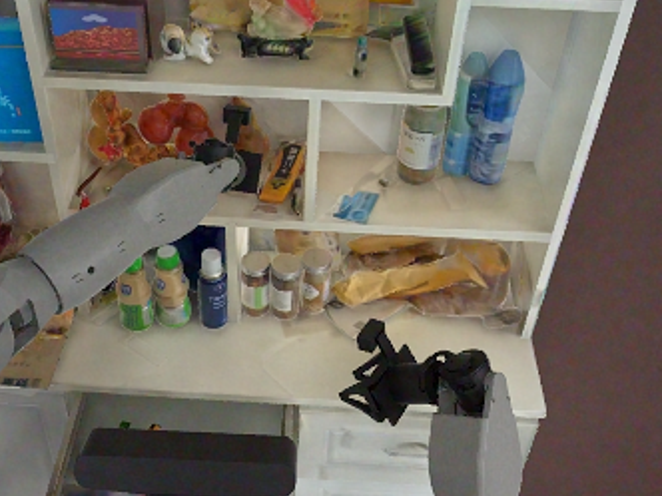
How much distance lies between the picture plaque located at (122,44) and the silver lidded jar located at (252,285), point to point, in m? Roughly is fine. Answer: 0.5 m
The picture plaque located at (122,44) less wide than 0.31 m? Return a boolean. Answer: true
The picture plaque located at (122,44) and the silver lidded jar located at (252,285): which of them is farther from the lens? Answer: the silver lidded jar
